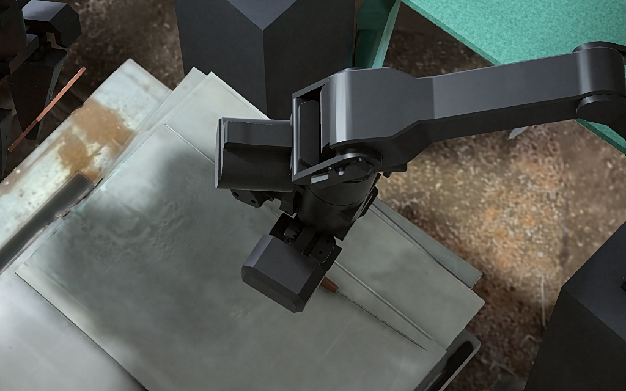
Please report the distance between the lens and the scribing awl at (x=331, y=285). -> 1.61m
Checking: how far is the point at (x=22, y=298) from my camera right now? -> 1.62m
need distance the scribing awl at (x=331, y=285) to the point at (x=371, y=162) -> 0.31m
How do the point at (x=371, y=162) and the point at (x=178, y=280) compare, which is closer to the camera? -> the point at (x=371, y=162)
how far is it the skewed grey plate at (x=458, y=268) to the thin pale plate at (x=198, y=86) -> 0.31m
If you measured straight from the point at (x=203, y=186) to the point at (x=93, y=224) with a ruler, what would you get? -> 0.11m
